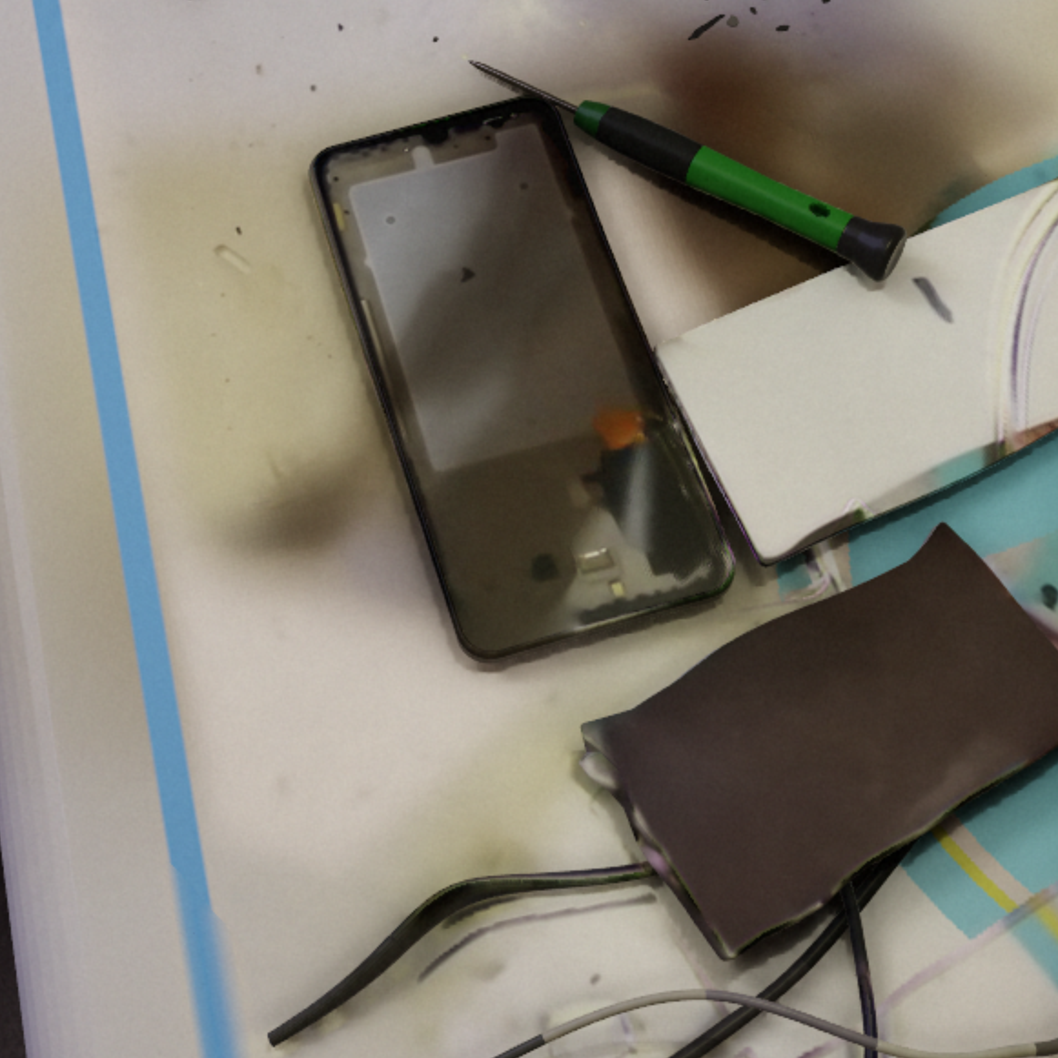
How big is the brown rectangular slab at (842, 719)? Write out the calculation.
True span ≈ 12.1 cm
Edges: (644, 854), (1017, 601)
Apparent span = √((1017 - 644)² + (854 - 601)²) = 451 px
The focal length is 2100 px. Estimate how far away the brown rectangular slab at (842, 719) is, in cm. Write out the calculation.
Depth = focal length · true span / apparent span = 2100 · 12.1 / 451 = 56.3 cm
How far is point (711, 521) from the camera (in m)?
0.569
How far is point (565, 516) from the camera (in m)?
0.571
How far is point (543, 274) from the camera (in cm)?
60.6
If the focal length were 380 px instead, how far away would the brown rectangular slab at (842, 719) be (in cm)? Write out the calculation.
Depth = focal length · true span / apparent span = 380 · 12.1 / 451 = 10.2 cm
